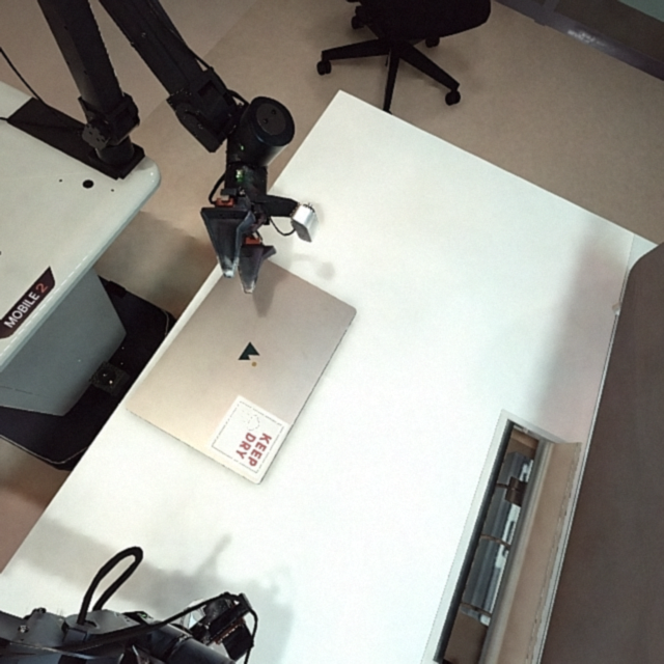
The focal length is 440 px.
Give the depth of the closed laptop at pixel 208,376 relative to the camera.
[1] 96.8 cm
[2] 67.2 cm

2

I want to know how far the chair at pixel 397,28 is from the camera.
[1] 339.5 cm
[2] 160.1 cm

2

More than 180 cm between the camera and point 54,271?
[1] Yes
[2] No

2

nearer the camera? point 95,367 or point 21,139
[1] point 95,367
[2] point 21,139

2

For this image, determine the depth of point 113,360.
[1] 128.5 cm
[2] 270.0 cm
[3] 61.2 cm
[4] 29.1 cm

1

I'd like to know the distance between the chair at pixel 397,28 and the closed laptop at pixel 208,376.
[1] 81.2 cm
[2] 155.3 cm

2

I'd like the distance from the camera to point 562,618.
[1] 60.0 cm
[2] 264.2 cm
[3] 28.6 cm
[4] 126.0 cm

1

